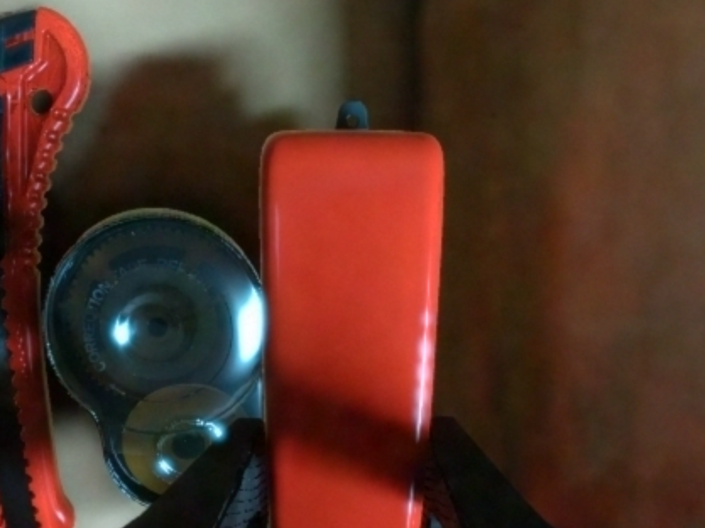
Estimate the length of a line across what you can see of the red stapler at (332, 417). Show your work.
True span ~ 2.1 cm
Edges: (265, 417), (429, 417)
Span in the image = 429 - 265 = 164 px
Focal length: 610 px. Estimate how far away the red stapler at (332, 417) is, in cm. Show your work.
Depth = focal length * true span / span in the image = 610 * 2.1 / 164 = 7.8 cm
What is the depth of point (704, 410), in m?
0.064
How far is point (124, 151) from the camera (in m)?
0.123
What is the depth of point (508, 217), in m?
0.105
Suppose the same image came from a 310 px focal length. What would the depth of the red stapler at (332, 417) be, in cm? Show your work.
Depth = focal length * true span / span in the image = 310 * 2.1 / 164 = 4.0 cm
